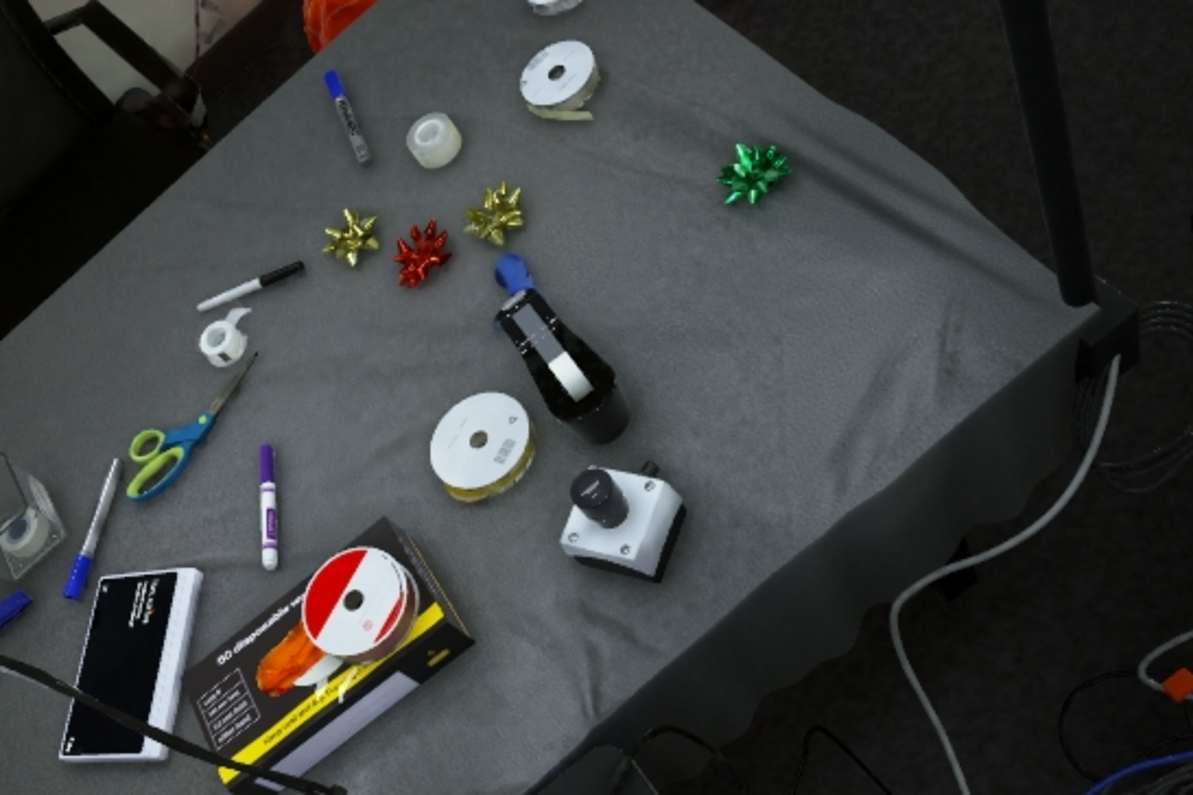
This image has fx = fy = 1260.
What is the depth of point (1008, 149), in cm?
189.8
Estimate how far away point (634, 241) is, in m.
1.204
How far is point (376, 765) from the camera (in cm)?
109.6
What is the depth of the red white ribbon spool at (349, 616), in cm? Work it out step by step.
Physical span ≈ 9.8 cm
Edge pixels: (319, 648), (401, 565)
Apparent span = √((401 - 319)² + (648 - 565)²) = 117 px
Depth = focal length · physical span / apparent span = 1260 · 9.8 / 117 = 105.5 cm
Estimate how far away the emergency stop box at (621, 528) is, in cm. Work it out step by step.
Physical span ≈ 8.5 cm
Edge pixels: (611, 572), (634, 474)
Apparent span = √((634 - 611)² + (572 - 474)²) = 101 px
Depth = focal length · physical span / apparent span = 1260 · 8.5 / 101 = 106.0 cm
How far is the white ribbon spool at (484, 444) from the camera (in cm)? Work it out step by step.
Physical span ≈ 10.1 cm
Edge pixels: (437, 475), (528, 417)
Apparent span = √((528 - 437)² + (475 - 417)²) = 108 px
Depth = focal length · physical span / apparent span = 1260 · 10.1 / 108 = 117.8 cm
